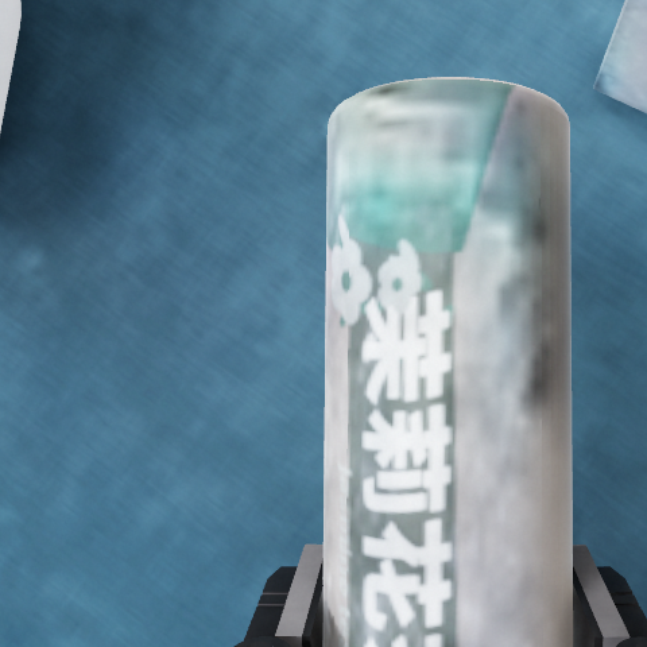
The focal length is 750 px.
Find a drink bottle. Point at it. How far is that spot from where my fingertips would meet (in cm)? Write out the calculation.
Where the fingertips would meet: pixel (445, 588), depth: about 17.4 cm
Drink bottle: pixel (453, 312), depth: about 13.7 cm
Ahead = object depth - fingertip depth = 13.7 - 17.4 = -3.7 cm
Right of the fingertips: about 0.0 cm
Down from the fingertips: about -6.3 cm
Distance = sqrt(ahead^2 + right^2 + down^2) = sqrt((-3.7)^2 + 0.0^2 + (-6.3)^2) = 7.3 cm
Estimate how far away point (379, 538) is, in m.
0.139
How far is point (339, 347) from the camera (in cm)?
14.9
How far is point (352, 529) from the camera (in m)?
0.143
